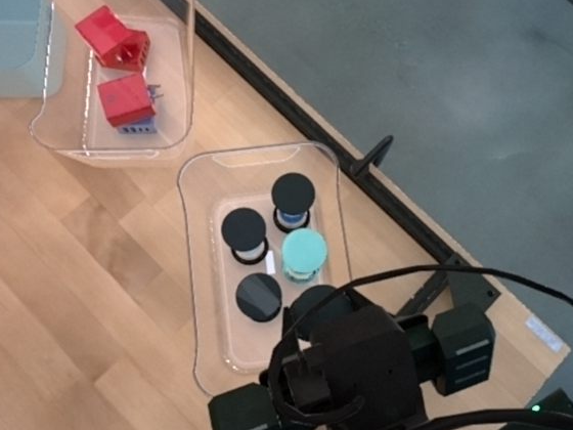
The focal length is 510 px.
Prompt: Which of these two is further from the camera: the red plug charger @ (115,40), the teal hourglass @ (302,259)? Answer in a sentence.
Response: As for the red plug charger @ (115,40) and the teal hourglass @ (302,259), the farther away is the red plug charger.

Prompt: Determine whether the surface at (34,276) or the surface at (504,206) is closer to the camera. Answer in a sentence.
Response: In the comparison between the surface at (34,276) and the surface at (504,206), the closer to the camera is the surface at (34,276).

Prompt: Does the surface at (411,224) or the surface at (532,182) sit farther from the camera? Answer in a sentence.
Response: Ranking the surface at (411,224) and the surface at (532,182) by depth, the farther comes out as the surface at (532,182).

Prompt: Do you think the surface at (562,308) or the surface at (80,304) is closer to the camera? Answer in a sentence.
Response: In the comparison between the surface at (562,308) and the surface at (80,304), the closer to the camera is the surface at (80,304).

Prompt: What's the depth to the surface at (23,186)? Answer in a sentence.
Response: The picture puts the surface at (23,186) at a depth of 25.3 inches.

